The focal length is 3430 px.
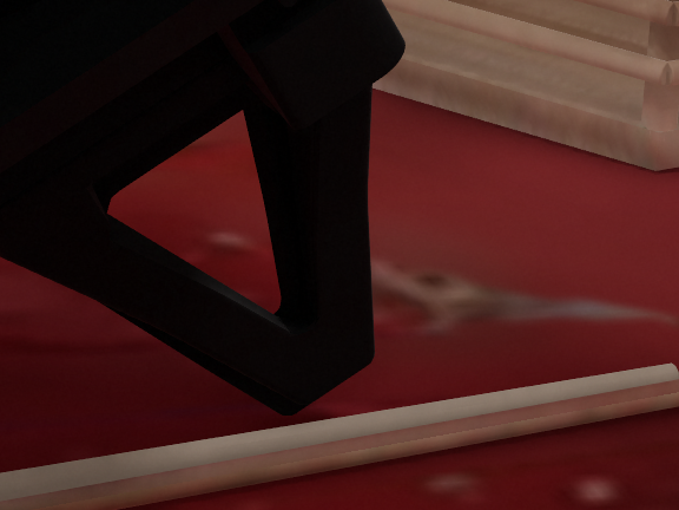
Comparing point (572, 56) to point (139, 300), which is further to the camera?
point (572, 56)

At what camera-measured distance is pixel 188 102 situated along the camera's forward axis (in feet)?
1.616

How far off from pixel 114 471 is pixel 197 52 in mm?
78

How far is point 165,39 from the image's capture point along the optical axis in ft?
1.491

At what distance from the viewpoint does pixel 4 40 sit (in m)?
0.468

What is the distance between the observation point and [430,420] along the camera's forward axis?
55.4 centimetres

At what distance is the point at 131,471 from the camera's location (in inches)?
21.10

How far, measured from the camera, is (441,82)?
26.24 inches

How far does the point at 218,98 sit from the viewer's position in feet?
1.621

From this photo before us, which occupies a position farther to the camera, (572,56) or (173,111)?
(572,56)

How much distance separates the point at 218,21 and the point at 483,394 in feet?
0.405

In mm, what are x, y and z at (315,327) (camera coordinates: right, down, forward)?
(-4, 11, 540)

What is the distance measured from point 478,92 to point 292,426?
13.4cm

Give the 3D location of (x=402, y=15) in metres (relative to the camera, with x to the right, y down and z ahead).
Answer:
(0.013, -0.048, 0.688)

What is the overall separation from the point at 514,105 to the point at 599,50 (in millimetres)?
26

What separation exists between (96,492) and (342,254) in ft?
0.174

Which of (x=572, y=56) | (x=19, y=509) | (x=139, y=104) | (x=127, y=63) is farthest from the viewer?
(x=572, y=56)

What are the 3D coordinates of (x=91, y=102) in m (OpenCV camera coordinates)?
(-0.033, -0.020, 0.455)

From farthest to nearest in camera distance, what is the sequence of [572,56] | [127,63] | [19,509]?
[572,56]
[19,509]
[127,63]

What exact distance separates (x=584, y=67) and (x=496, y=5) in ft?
0.108

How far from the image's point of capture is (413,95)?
67.1 centimetres

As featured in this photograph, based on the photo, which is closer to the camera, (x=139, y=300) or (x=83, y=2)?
(x=83, y=2)

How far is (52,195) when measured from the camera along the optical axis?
0.492 meters
